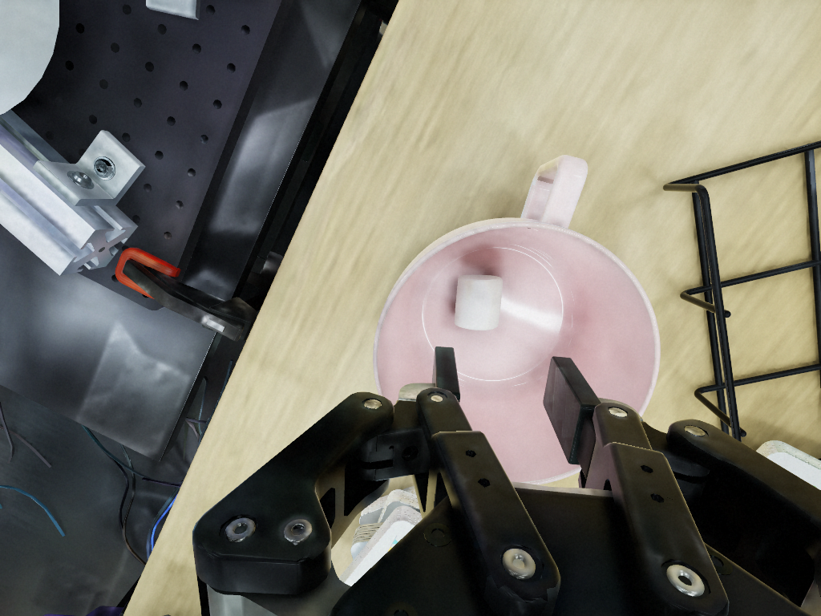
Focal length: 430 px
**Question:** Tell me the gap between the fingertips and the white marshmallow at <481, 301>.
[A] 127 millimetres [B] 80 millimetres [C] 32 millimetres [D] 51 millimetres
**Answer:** B

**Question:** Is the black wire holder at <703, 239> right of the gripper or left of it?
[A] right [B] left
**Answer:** A

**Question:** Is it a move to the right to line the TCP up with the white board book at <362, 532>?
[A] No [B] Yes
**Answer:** A

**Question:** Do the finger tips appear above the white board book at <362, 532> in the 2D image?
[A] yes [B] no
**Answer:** A

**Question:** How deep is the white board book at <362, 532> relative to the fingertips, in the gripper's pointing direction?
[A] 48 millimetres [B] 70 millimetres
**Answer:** B

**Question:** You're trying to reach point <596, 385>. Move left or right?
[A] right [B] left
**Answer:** A

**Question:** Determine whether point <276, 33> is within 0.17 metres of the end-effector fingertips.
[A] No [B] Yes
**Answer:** A

